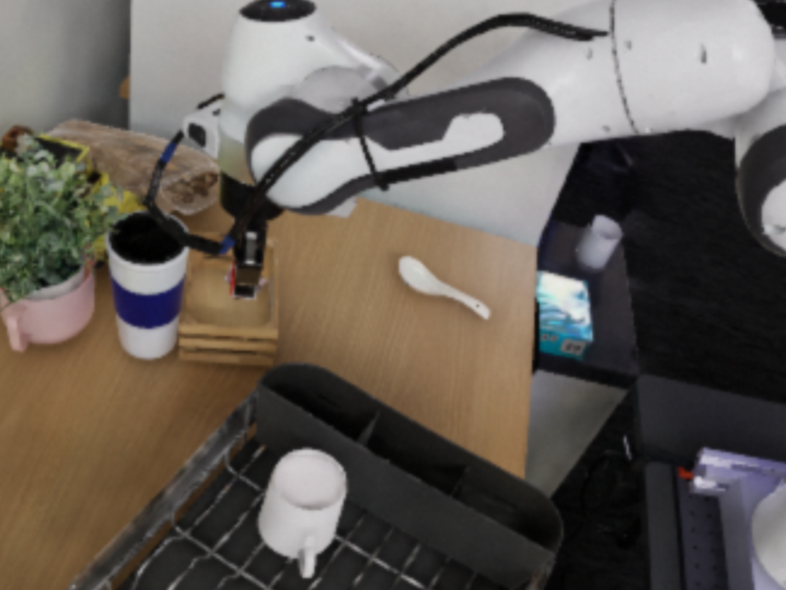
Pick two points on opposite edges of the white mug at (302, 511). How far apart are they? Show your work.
True span ≈ 6.7 cm
Endpoints: (263, 499), (337, 522)
Apparent span = √((337 - 263)² + (522 - 499)²) = 77 px
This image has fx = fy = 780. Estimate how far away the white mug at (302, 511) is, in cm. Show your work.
Distance = focal length × true span / apparent span = 780 × 6.7 / 77 = 67.9 cm
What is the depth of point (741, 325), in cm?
223.4
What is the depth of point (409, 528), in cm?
68.3
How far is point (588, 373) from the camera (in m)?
1.231
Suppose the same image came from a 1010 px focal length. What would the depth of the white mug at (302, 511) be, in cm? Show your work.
Distance = focal length × true span / apparent span = 1010 × 6.7 / 77 = 87.9 cm
